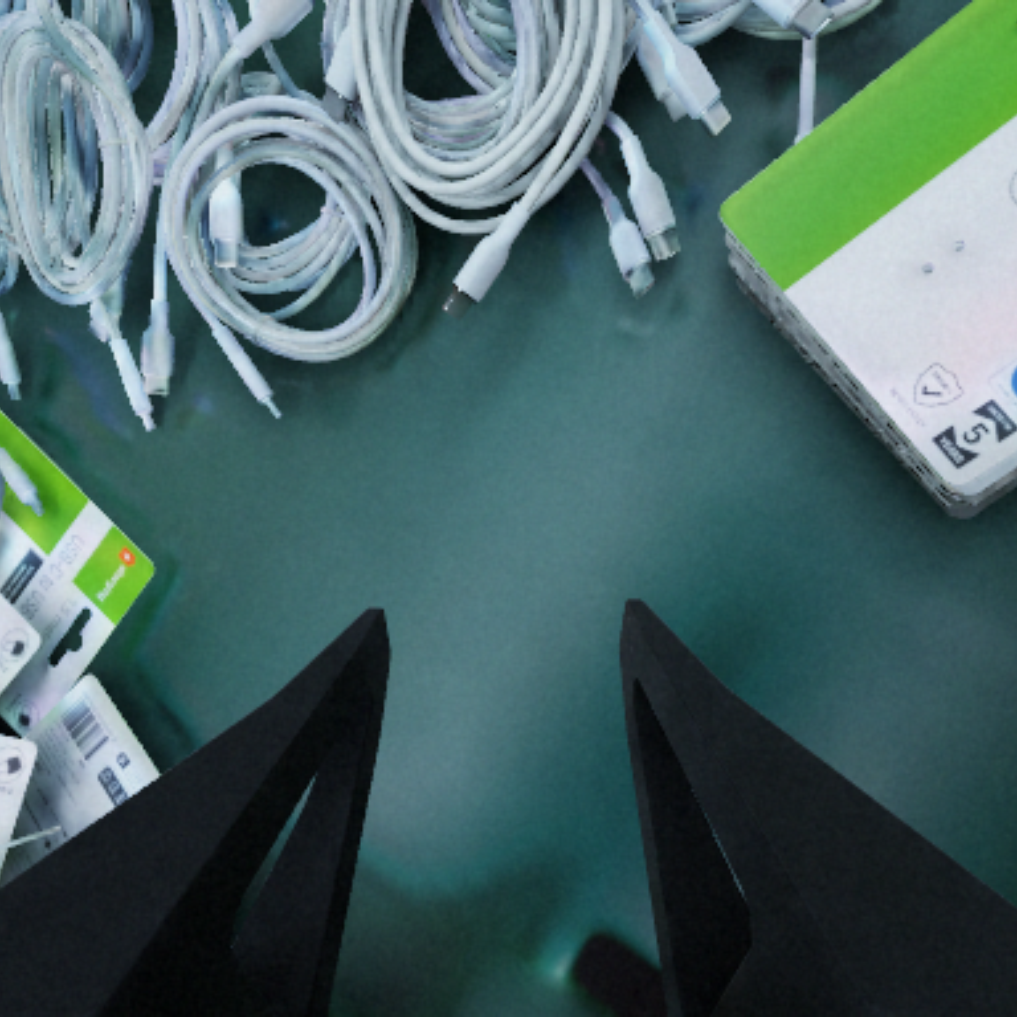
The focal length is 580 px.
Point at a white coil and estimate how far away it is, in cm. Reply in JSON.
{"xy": [199, 279], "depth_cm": 20.5}
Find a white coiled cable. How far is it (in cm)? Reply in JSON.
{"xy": [380, 35], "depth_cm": 16.5}
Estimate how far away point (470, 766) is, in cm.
20.5
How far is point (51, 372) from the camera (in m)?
0.25
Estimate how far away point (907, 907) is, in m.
0.05
